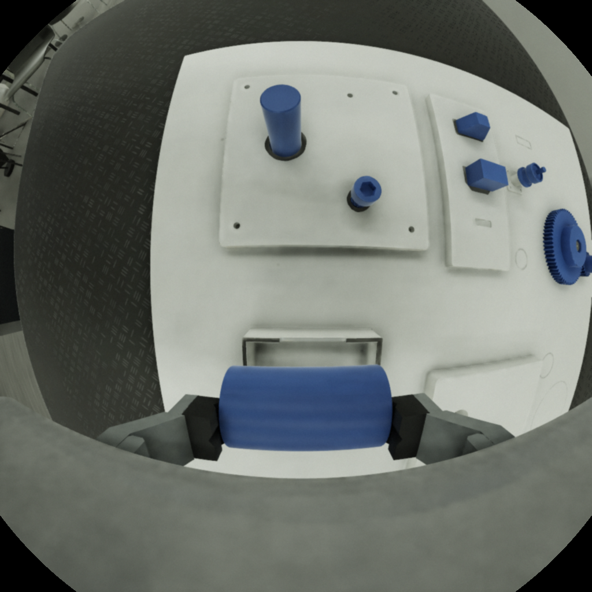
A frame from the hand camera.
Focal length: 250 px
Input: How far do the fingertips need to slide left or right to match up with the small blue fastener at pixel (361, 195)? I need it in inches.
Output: It's 1 inch right.
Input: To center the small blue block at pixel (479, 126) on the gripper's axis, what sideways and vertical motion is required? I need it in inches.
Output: That's 4 inches right and 6 inches up.
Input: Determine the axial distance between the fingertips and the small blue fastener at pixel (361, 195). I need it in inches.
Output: I'd say 1 inch.
